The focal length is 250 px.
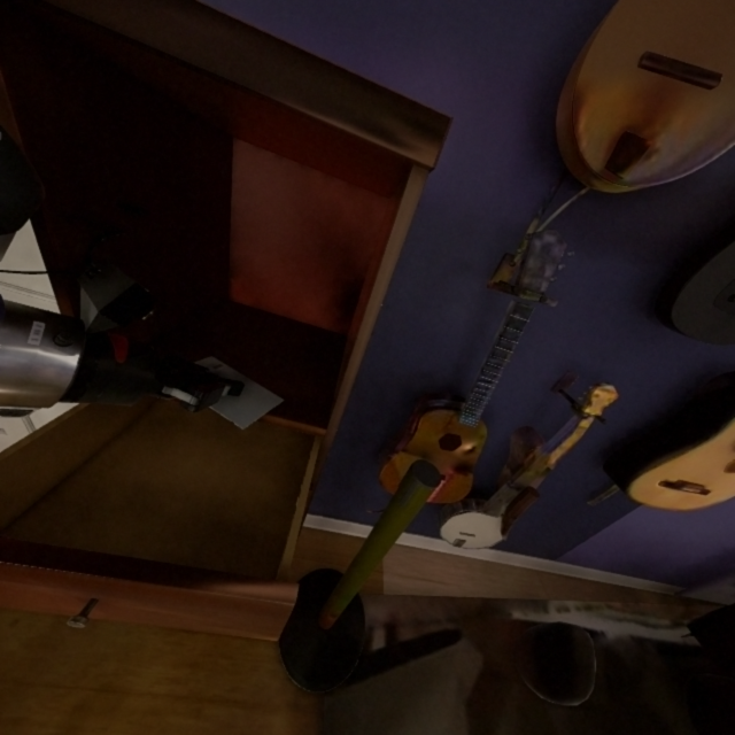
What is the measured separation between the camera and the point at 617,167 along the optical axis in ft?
1.391

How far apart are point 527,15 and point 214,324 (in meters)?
0.818

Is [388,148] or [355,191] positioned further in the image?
[355,191]

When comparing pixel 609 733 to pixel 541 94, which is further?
pixel 609 733

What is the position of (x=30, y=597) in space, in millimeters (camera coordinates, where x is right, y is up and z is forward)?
(-312, -213, 227)

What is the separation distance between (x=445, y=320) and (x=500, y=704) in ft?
4.968

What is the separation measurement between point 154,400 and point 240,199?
0.463m

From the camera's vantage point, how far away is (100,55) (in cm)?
25.3

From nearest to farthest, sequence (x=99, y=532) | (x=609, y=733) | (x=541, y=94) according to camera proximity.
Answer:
(x=99, y=532)
(x=541, y=94)
(x=609, y=733)

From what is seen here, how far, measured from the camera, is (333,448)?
0.997 meters

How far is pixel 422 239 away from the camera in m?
0.610

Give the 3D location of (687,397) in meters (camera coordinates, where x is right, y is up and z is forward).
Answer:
(1.093, -0.104, 0.839)

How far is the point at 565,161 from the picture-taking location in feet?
1.559

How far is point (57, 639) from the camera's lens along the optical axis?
78.8 cm

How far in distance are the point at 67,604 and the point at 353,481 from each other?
943mm

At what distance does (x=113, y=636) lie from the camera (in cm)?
82.4

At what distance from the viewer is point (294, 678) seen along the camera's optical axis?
2.781 ft
